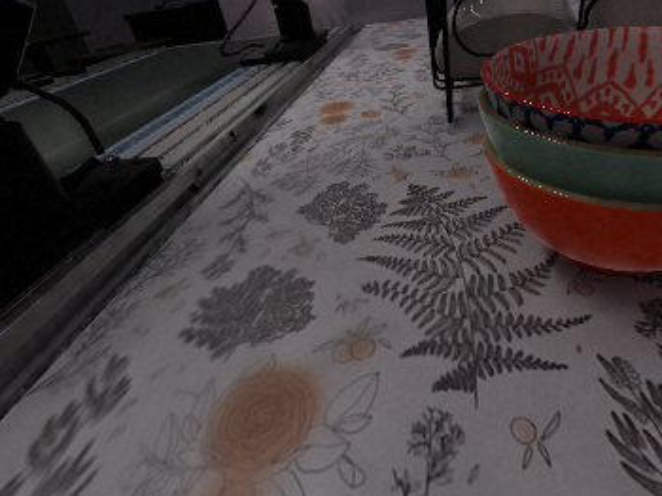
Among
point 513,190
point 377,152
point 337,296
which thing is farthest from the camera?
point 377,152

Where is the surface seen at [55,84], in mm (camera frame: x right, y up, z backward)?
(-530, 338, -866)

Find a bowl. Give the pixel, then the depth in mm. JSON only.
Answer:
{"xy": [557, 220], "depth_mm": 134}

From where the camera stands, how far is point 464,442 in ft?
0.433

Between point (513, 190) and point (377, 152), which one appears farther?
point (377, 152)

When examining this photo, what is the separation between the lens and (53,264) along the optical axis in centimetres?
28.0

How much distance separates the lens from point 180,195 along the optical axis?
0.367 meters

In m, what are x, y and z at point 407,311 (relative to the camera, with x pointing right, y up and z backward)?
(0.037, -0.026, -0.181)

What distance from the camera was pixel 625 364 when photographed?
0.443 ft

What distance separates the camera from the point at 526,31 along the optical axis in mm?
330

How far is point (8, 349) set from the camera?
0.236 metres

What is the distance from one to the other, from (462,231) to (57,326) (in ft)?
0.782

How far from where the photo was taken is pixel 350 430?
0.146 m

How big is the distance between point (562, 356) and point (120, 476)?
6.27 inches

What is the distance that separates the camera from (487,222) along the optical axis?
21.6cm

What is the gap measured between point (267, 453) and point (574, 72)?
8.39 inches

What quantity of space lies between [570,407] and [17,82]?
33.6cm

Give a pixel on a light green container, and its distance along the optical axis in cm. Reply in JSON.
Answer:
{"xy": [630, 184], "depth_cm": 10.7}
